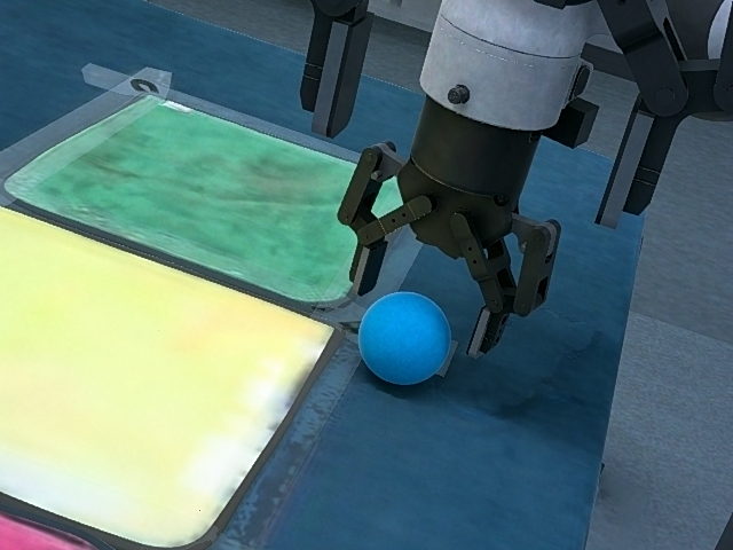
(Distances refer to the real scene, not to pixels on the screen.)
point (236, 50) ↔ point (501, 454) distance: 68.8 cm.
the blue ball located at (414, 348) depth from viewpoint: 78.7 cm.
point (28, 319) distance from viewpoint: 77.4 cm.
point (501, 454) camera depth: 77.8 cm.
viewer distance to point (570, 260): 106.0 cm.
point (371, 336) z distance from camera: 79.5 cm.
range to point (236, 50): 132.0 cm.
